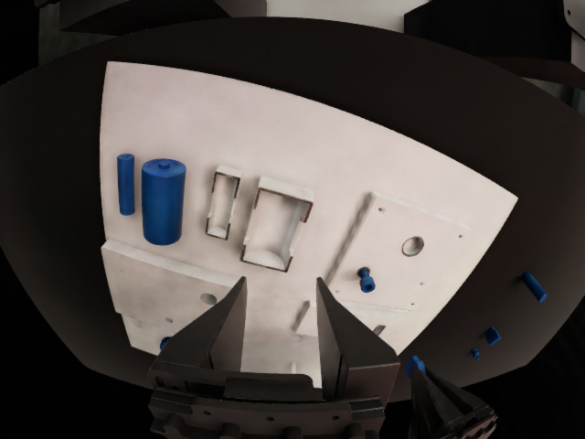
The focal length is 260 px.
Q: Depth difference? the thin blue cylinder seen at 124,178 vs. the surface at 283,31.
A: 0.029 m
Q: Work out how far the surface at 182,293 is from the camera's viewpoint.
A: 0.232 m
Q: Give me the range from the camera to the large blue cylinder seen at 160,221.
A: 0.171 m
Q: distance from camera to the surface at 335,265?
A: 0.229 m
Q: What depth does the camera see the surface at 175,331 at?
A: 0.267 m
